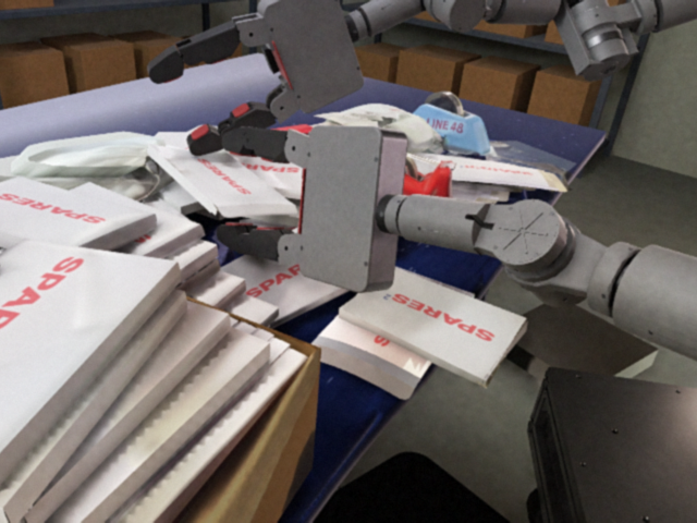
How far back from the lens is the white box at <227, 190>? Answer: It's about 83.9 cm away.
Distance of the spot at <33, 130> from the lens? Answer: Close to 128.0 cm.
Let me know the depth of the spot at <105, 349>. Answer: It's roughly 36.4 cm from the lens.
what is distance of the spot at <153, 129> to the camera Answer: Roughly 134.6 cm.
